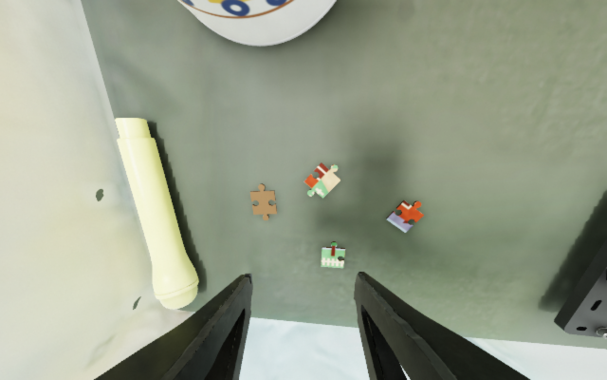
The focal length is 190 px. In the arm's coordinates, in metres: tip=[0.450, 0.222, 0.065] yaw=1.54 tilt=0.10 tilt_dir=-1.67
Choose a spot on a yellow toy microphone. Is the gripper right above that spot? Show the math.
Yellow toy microphone: pixel (180, 290)
Going straight down, the gripper lands at: (313, 190)
Gap right in the image ≈ -0.165 m
Gap up in the image ≈ -0.127 m
Image right, in the arm's axes = (cos(yaw), sin(yaw)) = (cos(1.54), sin(1.54)) = (0.031, 1.000)
Image up, in the arm's axes = (-sin(yaw), cos(yaw)) = (-1.000, 0.031)
Move = gap right · image right + gap up · image up = -0.165 · (0.031, 1.000) + (-0.127) · (-1.000, 0.031) = (0.122, -0.169) m
New position = tip + move = (0.450, 0.222) + (0.122, -0.169) = (0.572, 0.053) m
Length of the move = √(0.122² + (-0.169)²) = 0.208 m
Lined up (within 0.02 m)? 0.208 ≥ 0.02, so no
